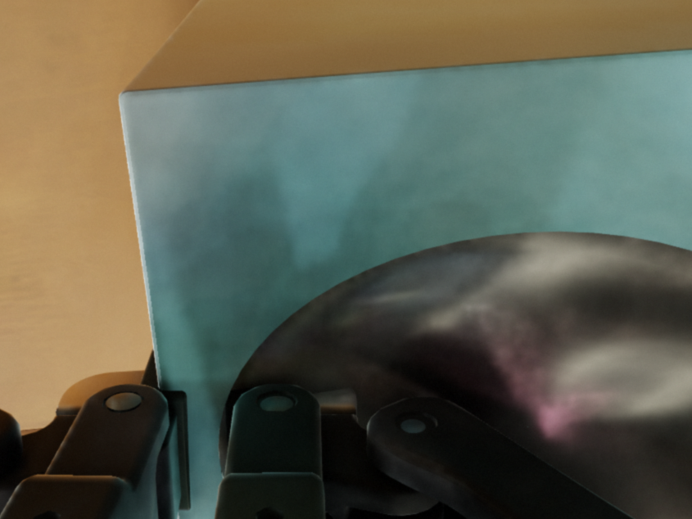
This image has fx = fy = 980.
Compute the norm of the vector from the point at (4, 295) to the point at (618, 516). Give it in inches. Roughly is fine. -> around 9 in
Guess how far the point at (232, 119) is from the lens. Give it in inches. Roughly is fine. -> around 5 in
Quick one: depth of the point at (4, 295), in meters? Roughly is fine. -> around 0.29 m
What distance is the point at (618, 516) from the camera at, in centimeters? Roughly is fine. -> around 11 cm
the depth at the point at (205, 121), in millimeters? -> around 125 mm
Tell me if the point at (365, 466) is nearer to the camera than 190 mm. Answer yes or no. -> yes
